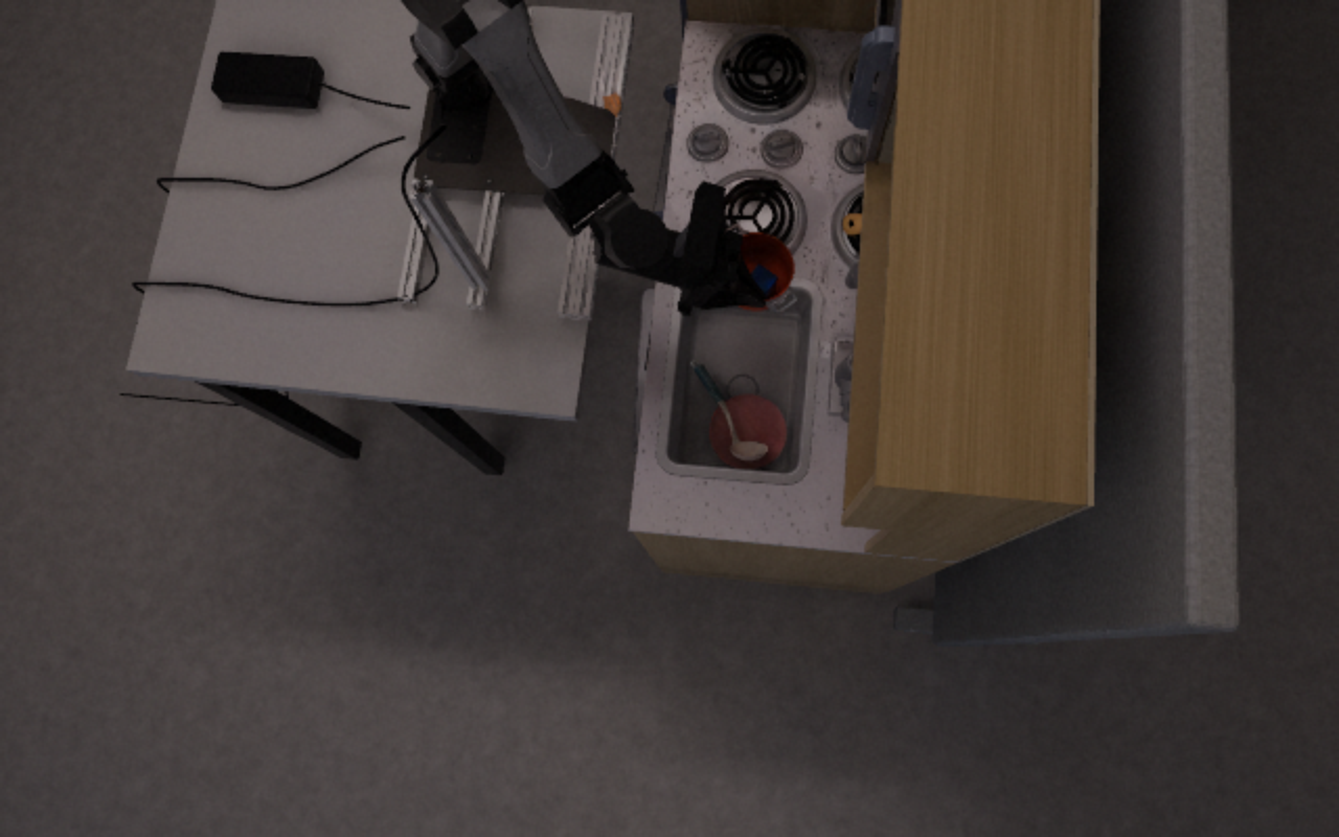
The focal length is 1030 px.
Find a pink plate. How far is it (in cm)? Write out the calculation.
Pixel: (760, 425)
Opposite edges: (709, 432), (786, 432)
Size in the image = 786 − 709 = 77 px
Actual size ≈ 9.7 cm
Depth = focal length × actual size ÷ size in the image = 1030 × 9.7 ÷ 77 = 129.8 cm
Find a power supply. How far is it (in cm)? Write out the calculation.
Pixel: (268, 78)
Opposite edges: (213, 76), (317, 83)
Size in the image = √((317 − 213)² + (83 − 76)²) = 104 px
Actual size ≈ 13.3 cm
Depth = focal length × actual size ÷ size in the image = 1030 × 13.3 ÷ 104 = 131.7 cm
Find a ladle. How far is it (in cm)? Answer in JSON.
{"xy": [741, 450], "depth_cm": 129.8}
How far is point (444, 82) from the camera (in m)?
1.15
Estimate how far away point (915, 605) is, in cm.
177.5
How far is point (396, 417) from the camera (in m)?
1.90
